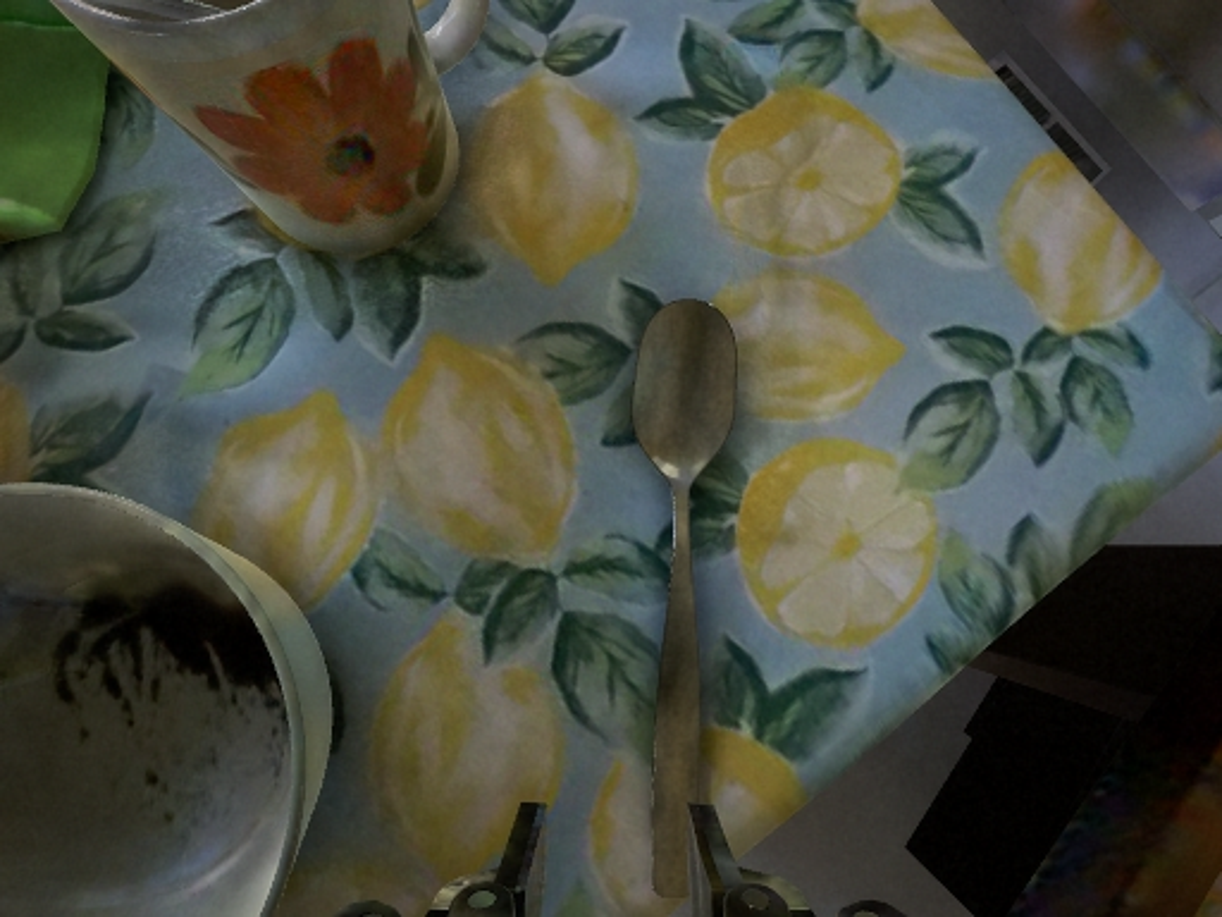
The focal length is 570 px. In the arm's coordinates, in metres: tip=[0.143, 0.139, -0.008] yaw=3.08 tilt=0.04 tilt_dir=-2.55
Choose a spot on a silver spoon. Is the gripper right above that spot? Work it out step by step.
Silver spoon: at (693, 352)
Spot straight below the gripper: (611, 765)
Gap right in the picture ≈ 0.030 m
Gap up in the picture ≈ 0.146 m
Picture right, in the arm's axes = (cos(yaw), sin(yaw)) = (cos(3.08), sin(3.08)) = (-0.998, 0.062)
Picture up, in the arm's axes = (-sin(yaw), cos(yaw)) = (-0.062, -0.998)
Move = gap right × picture right + gap up × picture up = 0.030 × (-0.998, 0.062) + 0.146 × (-0.062, -0.998) = (-0.039, -0.144) m
New position = tip + move = (0.143, 0.139) + (-0.039, -0.144) = (0.104, -0.005) m
Length of the move = √((-0.039)² + (-0.144)²) = 0.149 m
Lined up (within 0.02 m)? 0.149 ≥ 0.02, so no
